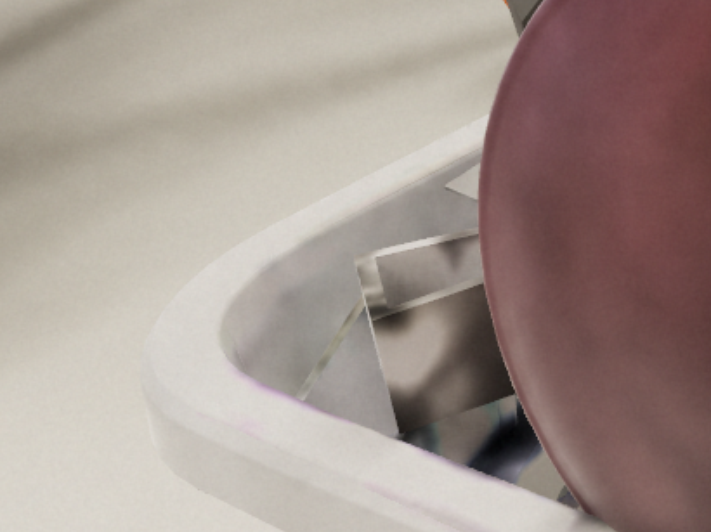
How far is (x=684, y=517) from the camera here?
1.901ft

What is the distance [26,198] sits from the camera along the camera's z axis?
168.8 cm

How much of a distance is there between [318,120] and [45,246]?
148mm

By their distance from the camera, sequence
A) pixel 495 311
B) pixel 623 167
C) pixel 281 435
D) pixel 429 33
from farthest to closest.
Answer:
pixel 429 33 → pixel 281 435 → pixel 495 311 → pixel 623 167

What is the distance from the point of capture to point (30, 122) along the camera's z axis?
5.883ft

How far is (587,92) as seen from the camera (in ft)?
1.825

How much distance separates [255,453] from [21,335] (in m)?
0.871

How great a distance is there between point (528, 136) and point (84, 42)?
1.338 m

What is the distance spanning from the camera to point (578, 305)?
1.875ft

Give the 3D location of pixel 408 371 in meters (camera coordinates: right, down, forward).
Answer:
(0.009, 0.018, 0.657)

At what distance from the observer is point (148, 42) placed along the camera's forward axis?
1.869 meters

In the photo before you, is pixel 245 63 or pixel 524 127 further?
pixel 245 63

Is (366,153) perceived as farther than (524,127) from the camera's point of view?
Yes

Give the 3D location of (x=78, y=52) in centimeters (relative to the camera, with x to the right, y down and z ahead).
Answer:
(-13.8, -10.6, 188.1)

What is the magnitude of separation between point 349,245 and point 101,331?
0.769 metres

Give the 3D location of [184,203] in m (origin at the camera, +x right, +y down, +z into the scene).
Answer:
(-0.074, -0.027, 1.631)

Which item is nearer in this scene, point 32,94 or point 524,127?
point 524,127

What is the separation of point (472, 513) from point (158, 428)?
0.318 ft

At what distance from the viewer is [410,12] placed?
181.1cm

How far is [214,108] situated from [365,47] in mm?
82

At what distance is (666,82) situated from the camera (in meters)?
0.544

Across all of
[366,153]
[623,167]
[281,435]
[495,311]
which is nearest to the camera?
[623,167]

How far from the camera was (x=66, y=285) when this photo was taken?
61.83 inches
